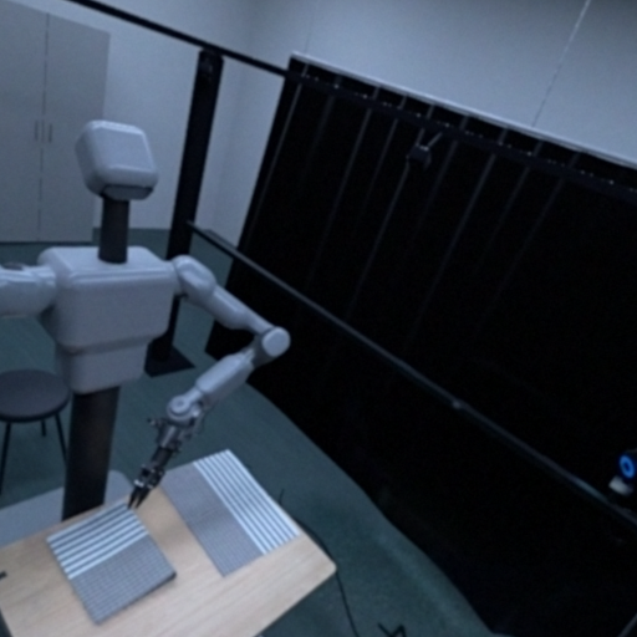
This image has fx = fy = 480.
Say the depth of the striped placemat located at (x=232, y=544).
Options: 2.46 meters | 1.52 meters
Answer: 1.52 meters
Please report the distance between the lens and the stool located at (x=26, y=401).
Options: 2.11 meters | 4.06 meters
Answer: 2.11 meters
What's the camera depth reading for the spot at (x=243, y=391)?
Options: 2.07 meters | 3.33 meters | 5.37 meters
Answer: 3.33 meters
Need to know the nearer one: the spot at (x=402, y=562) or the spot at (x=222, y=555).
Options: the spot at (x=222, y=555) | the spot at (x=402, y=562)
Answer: the spot at (x=222, y=555)
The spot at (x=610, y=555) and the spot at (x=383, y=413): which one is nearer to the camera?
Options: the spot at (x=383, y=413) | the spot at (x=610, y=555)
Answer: the spot at (x=610, y=555)
